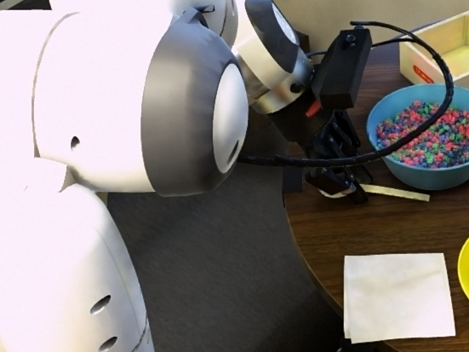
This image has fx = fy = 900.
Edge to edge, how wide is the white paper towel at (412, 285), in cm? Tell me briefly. Just about 12.4 cm.
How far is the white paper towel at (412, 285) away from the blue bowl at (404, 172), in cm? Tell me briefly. approx 15.7 cm
